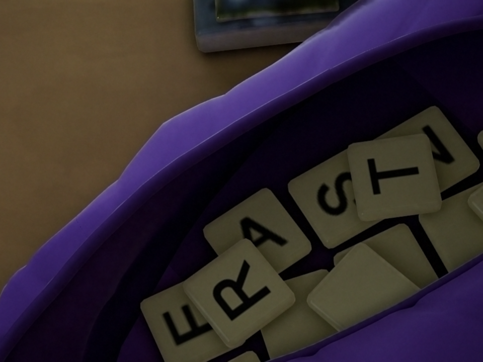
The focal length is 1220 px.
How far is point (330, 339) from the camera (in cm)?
26.0
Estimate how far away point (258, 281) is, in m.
0.271
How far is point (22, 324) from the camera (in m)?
0.246
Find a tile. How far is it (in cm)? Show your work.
Position in the image: (240, 289)
Edges: (204, 318), (272, 267)
Apparent size = sqrt((272 - 204)**2 + (318 - 267)**2) = 85 px
Real size ~ 1.9 cm
Depth = focal length * real size / apparent size = 1220 * 1.9 / 85 = 27.3 cm
